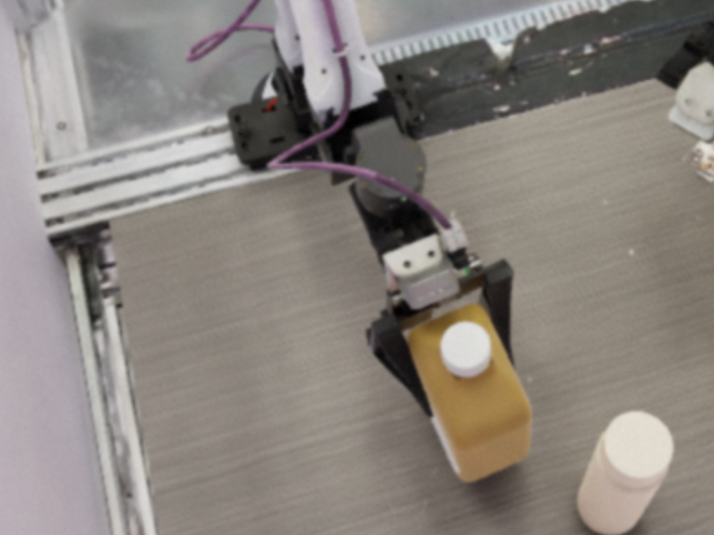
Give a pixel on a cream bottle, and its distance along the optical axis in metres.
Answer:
[603,494], 0.986 metres

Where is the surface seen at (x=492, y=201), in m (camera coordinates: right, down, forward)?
(0.142, -0.070, 1.247)

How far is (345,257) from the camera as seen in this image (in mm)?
1232

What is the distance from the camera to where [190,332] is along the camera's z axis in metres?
1.209

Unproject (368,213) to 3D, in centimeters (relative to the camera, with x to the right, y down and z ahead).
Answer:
(1.0, -4.6, 102.3)

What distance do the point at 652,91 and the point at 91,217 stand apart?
2.032 ft

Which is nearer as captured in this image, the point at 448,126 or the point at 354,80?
the point at 354,80

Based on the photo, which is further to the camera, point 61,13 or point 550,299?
point 61,13

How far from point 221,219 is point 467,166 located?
0.873 feet

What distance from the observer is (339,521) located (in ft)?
3.672

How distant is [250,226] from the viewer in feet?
4.114

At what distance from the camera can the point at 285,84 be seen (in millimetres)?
1153

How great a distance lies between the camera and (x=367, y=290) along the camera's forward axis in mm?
1215

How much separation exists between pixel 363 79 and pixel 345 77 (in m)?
0.022

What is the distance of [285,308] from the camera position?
1.213m

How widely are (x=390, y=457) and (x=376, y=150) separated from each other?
0.331 m

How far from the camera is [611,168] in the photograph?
125.3 cm

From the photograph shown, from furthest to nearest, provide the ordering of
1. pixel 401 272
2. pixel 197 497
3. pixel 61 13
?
pixel 61 13 > pixel 197 497 > pixel 401 272
